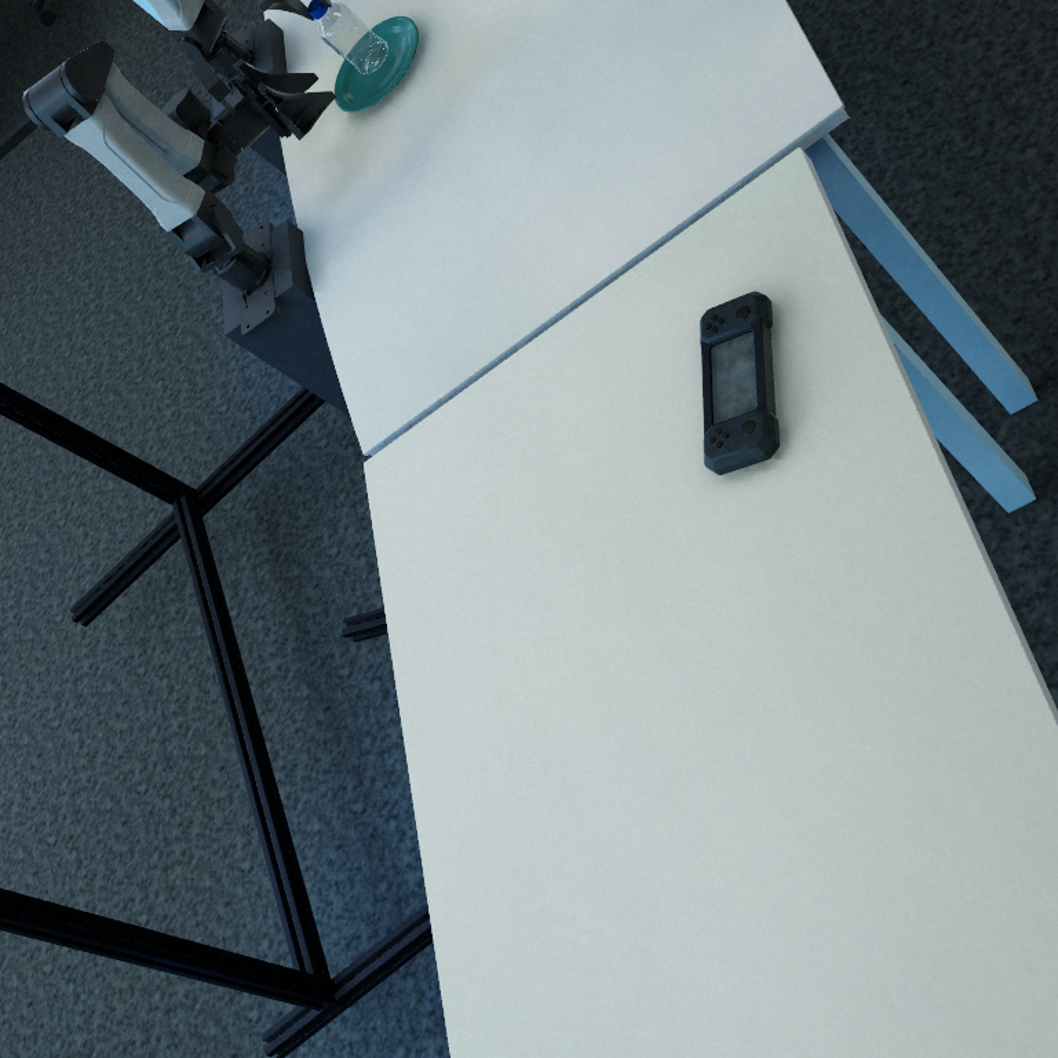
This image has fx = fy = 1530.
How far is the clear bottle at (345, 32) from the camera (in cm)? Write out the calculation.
Actual size ≈ 11.3 cm
Edges: (325, 13), (380, 66)
Size in pixels = √((380 - 325)² + (66 - 13)²) = 76 px
Distance = focal length · actual size / size in pixels = 1530 · 11.3 / 76 = 227.5 cm
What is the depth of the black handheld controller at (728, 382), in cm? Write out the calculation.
Actual size ≈ 7.9 cm
Edges: (702, 383), (774, 382)
Size in pixels = √((774 - 702)² + (383 - 382)²) = 72 px
Distance = focal length · actual size / size in pixels = 1530 · 7.9 / 72 = 167.9 cm
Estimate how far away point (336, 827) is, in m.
2.813
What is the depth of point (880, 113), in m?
2.691
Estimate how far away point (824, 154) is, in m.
1.818
